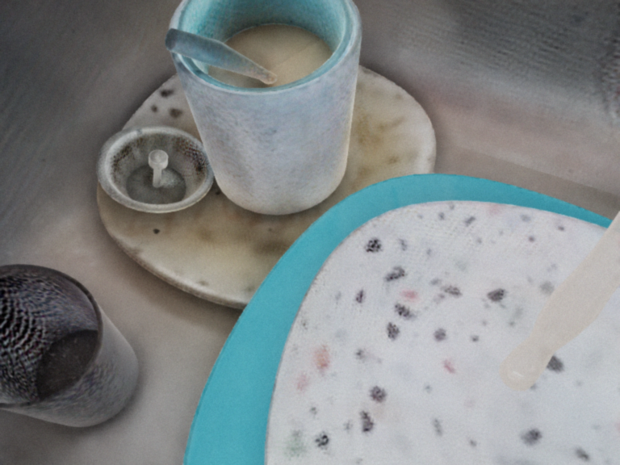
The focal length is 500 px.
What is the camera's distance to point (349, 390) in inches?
8.28

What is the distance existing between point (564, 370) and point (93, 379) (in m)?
0.187

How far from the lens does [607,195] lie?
0.949ft

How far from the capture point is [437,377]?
0.692 ft

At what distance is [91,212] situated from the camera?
0.293 metres

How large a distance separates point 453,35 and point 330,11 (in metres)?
0.105

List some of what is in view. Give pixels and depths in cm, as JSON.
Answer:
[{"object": "mug", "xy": [281, 154], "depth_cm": 23.5}, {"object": "spoon", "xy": [217, 54], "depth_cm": 20.9}, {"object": "drain strainer", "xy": [183, 175], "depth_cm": 29.6}]

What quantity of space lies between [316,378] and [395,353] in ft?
0.117

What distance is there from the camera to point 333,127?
236 mm

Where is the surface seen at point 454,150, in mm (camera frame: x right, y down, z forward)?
(89, -51, 311)

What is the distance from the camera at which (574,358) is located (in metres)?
0.209

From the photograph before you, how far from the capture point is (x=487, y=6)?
0.928 feet

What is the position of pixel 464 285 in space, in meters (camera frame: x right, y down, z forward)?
(0.070, 0.024, 0.227)

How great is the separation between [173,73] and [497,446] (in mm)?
287

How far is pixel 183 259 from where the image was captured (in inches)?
10.41

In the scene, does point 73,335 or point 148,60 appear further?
point 148,60

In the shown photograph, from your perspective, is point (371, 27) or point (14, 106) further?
point (371, 27)

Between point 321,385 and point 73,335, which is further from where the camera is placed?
point 73,335
